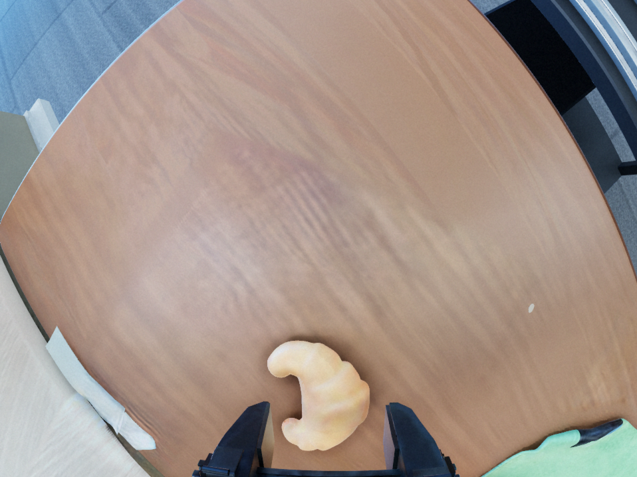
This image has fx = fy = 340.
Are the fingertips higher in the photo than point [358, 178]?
no
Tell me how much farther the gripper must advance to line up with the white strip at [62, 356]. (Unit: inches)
1.0
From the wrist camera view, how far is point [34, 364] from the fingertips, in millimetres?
199
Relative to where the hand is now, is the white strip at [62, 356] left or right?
left
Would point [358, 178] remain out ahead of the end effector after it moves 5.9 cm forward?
no
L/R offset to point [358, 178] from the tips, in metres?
right: 0.014
